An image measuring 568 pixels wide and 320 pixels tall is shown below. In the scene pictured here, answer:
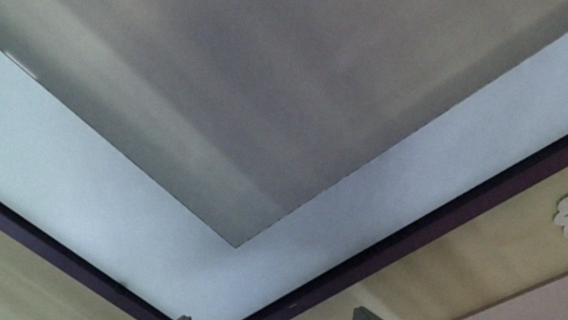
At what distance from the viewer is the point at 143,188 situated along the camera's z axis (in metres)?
0.172

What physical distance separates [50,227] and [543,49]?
18.0 cm

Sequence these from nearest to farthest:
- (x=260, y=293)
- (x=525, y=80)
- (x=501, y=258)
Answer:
1. (x=525, y=80)
2. (x=260, y=293)
3. (x=501, y=258)

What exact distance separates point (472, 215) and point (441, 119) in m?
0.040

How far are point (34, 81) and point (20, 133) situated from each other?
2.1cm

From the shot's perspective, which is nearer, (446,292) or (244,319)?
(244,319)

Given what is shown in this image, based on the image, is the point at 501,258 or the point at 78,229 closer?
the point at 78,229

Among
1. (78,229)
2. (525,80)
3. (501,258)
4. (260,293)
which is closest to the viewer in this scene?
(525,80)

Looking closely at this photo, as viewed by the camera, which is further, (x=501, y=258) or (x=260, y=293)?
(x=501, y=258)

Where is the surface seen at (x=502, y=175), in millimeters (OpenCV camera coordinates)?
(75, 5, 172)

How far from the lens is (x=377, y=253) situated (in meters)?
0.187

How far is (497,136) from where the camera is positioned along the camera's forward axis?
0.165 meters

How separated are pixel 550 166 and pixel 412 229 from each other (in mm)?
50

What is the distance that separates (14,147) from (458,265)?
192mm

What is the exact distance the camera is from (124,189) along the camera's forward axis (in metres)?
0.172

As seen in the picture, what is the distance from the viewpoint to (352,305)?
239 mm

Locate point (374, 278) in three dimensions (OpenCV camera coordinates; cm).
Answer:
(4.2, 5.6, 22.9)

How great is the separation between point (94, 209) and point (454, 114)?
0.131 metres

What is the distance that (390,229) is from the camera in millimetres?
185

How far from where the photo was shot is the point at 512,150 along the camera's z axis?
168 millimetres

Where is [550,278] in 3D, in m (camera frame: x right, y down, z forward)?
(0.122, 0.055, 0.230)

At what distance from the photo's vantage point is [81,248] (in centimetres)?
18.7

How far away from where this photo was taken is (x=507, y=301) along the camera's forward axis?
0.770 ft
